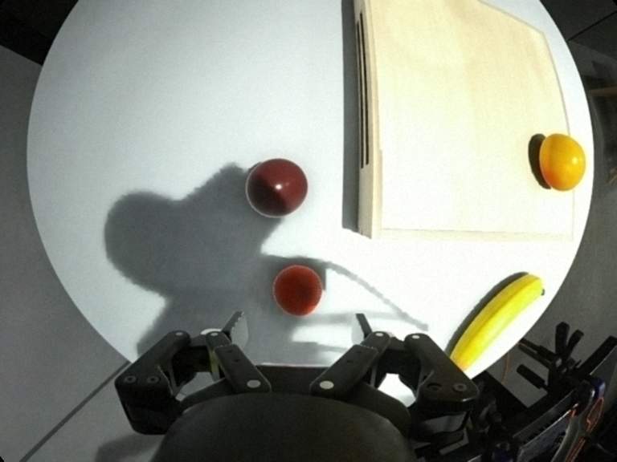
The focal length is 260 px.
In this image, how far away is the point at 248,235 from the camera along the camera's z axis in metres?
0.26

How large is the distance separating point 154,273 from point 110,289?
78 mm

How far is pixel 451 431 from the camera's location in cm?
7.0

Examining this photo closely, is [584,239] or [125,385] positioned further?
[584,239]

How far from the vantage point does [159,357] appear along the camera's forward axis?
9.6 centimetres

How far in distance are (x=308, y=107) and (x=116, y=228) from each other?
255 mm

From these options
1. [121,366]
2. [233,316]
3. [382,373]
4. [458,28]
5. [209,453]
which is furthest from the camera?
[121,366]

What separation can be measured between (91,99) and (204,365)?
1.189 ft

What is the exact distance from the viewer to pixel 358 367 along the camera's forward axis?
0.09 m

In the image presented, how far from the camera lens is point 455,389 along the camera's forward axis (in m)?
0.07

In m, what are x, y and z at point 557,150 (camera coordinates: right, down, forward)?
(0.240, -0.078, 0.164)

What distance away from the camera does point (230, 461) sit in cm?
3.0

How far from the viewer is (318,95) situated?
0.25 m

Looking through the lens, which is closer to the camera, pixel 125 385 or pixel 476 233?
pixel 125 385

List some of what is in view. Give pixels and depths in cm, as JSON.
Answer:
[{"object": "orange fruit", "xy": [567, 168], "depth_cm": 16.0}, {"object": "yellow banana", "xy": [467, 351], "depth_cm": 23.8}, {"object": "dark red plum", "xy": [275, 194], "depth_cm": 20.5}, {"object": "small red fruit", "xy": [301, 296], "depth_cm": 21.8}]

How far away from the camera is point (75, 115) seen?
0.24 metres

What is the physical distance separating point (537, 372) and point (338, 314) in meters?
1.89

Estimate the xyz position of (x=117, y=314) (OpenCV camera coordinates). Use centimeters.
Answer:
(-24.0, 10.6, 25.9)
